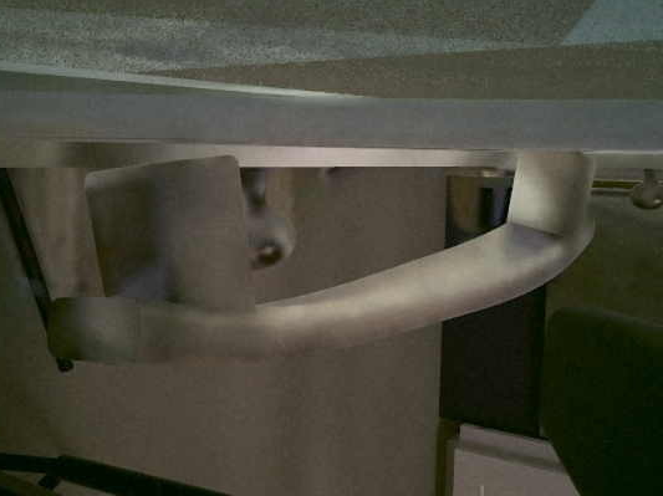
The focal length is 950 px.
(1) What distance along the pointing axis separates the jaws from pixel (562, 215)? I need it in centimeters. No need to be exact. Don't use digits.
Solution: eight centimetres
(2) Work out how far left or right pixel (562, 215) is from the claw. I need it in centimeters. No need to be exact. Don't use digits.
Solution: five centimetres to the right
